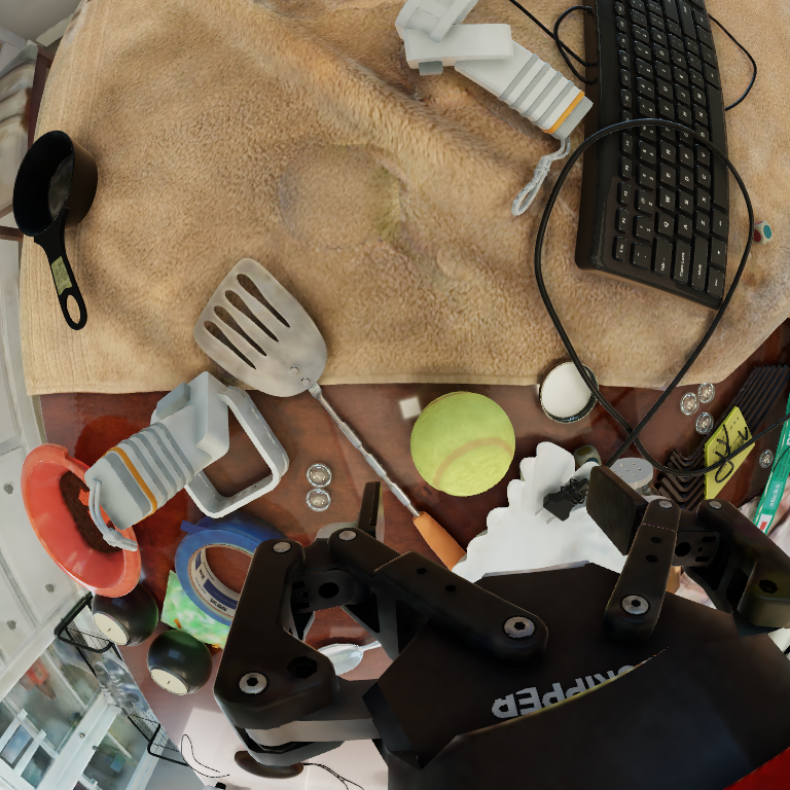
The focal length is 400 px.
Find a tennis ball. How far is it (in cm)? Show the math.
Pixel: (460, 423)
Opposite edges: (410, 443), (515, 443)
Span in the image = 515 - 410 = 105 px
True span ≈ 6.1 cm
Distance = focal length * true span / span in the image = 400 * 6.1 / 105 = 23.2 cm
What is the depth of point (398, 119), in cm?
20.3
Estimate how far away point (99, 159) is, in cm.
22.2
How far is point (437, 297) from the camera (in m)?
0.25
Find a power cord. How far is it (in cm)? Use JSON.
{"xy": [550, 310], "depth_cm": 23.8}
